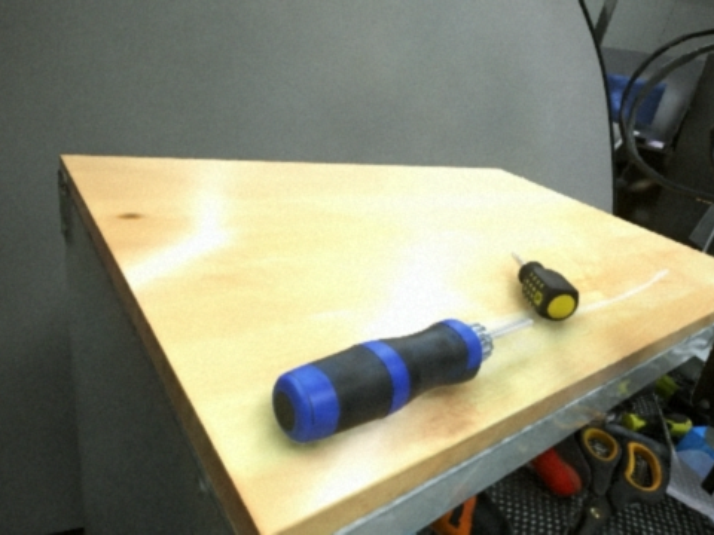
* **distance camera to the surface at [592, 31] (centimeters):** 100
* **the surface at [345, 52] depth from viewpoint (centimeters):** 81
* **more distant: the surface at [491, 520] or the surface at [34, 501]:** surface at [34, 501]
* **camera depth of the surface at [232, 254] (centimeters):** 36
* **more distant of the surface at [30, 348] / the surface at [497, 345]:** surface at [30, 348]
